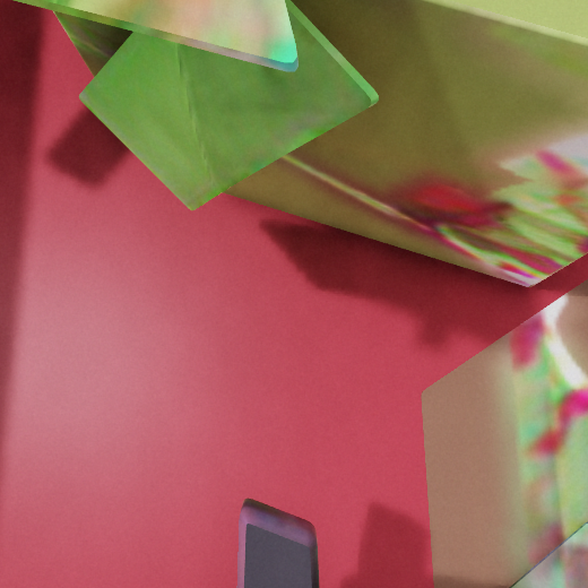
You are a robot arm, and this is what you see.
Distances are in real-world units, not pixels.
The spot at (496, 526) and the spot at (184, 482) are 5.0 inches apart.
The spot at (244, 362) lies at roughly 9.3 inches from the camera.
The range from the camera to the spot at (89, 223) is 9.9 inches.
A straight line from the spot at (244, 362) to the spot at (89, 223) would be 3.8 inches long.
From where the picture was taken, the spot at (504, 461) is about 8.8 inches away.
The spot at (521, 146) and the spot at (184, 482) differ in depth, and the closer of them is the spot at (521, 146).
From the lens, the spot at (496, 526) is about 8.6 inches away.
